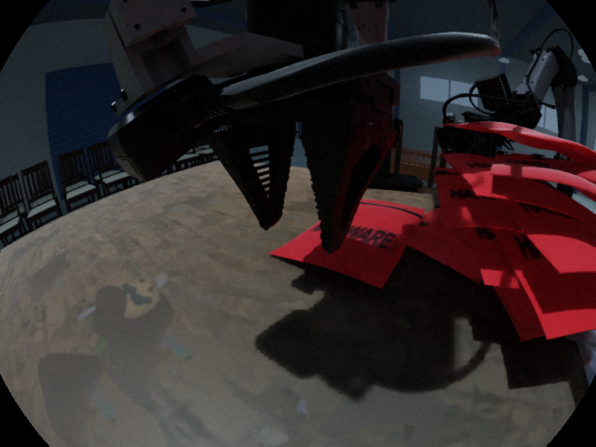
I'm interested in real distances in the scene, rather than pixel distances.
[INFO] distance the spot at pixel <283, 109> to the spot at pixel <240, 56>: 29 millimeters
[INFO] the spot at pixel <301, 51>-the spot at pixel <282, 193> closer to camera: The spot at pixel <301, 51>
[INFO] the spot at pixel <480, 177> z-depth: 97 millimeters
